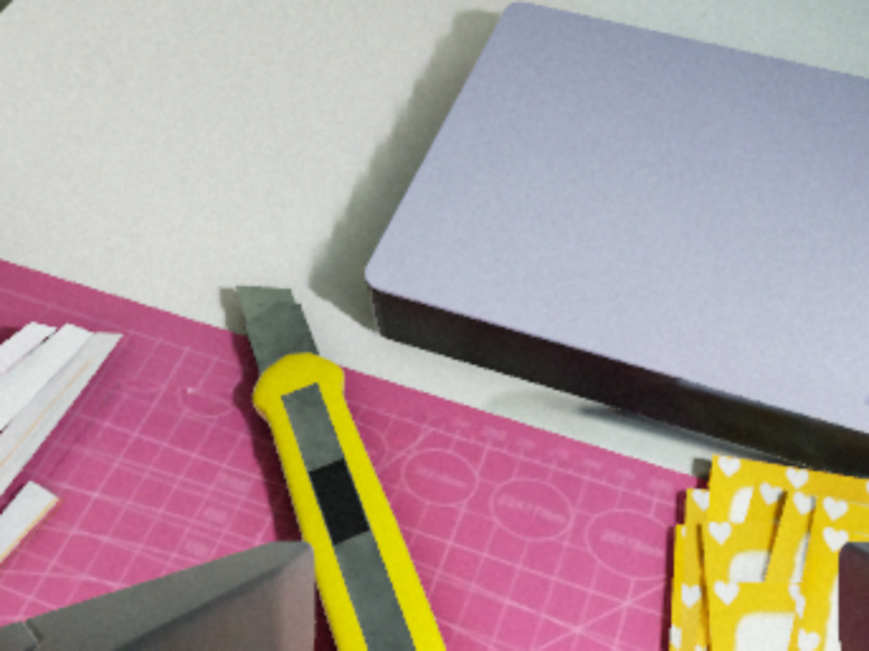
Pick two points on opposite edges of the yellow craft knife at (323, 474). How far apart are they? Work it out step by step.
Real size ≈ 2.2 cm
Edges: (288, 487), (367, 458)
Size in the image = √((367 - 288)² + (487 - 458)²) = 84 px
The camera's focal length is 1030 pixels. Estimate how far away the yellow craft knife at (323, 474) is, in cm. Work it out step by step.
Depth = focal length × real size / size in the image = 1030 × 2.2 / 84 = 27.0 cm
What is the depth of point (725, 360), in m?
0.289
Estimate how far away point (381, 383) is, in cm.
31.5
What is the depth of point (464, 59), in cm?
41.0
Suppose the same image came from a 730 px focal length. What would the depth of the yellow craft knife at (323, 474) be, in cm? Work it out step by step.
Depth = focal length × real size / size in the image = 730 × 2.2 / 84 = 19.1 cm
